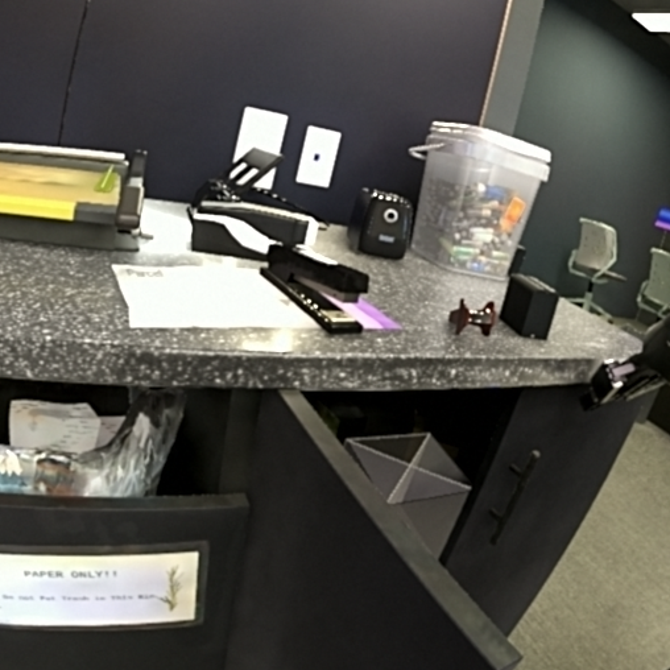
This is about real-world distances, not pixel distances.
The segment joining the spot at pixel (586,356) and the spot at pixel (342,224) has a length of 62 cm.
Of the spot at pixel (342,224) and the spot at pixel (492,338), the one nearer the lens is the spot at pixel (492,338).
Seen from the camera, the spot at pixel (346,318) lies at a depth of 46 cm.
